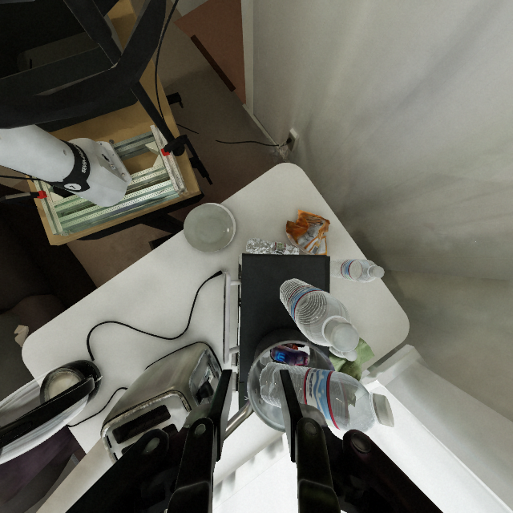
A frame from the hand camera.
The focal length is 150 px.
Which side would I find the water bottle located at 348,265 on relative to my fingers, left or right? Right
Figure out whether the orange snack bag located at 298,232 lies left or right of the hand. Right
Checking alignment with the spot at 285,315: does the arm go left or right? Right
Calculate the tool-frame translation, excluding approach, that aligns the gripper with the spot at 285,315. Right 0.066 m, then down 0.024 m
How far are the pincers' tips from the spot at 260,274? 0.229 m
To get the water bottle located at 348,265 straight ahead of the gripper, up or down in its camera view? Up
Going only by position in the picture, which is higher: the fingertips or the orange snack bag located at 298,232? The orange snack bag located at 298,232
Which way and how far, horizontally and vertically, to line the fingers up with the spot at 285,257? Right 0.067 m, then up 0.106 m
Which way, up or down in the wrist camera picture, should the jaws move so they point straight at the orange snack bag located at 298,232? Up
